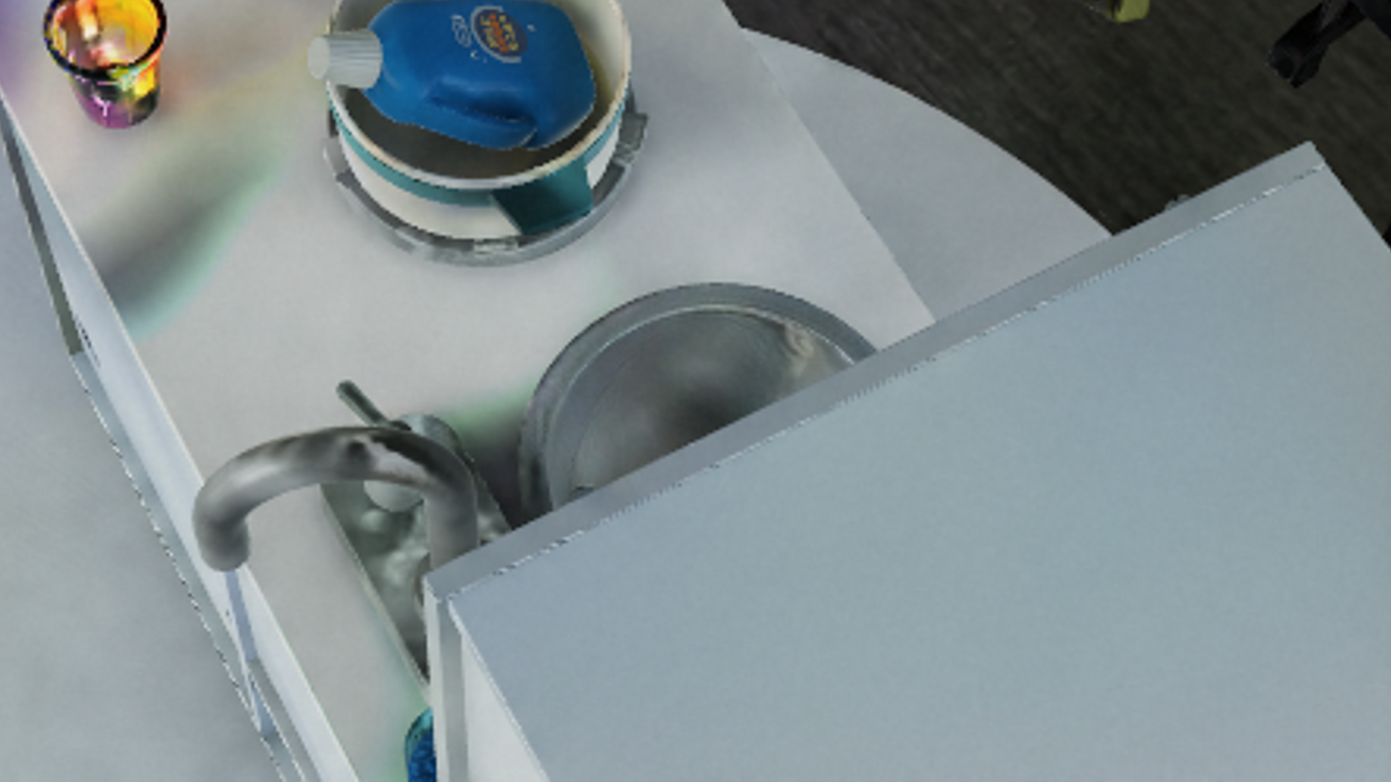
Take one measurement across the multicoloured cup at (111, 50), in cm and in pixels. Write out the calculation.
True size ≈ 4.8 cm
Edge pixels: (47, 50), (163, 50)
Size in pixels = 163 − 47 = 116 px
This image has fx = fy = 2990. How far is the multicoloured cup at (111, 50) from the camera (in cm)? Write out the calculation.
Depth = focal length × true size / size in pixels = 2990 × 4.8 / 116 = 123.7 cm
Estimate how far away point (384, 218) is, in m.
1.249
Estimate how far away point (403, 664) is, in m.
1.166
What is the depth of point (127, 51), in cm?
129.1
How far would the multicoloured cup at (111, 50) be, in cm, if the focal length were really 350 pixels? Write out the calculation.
Depth = focal length × true size / size in pixels = 350 × 4.8 / 116 = 14.5 cm
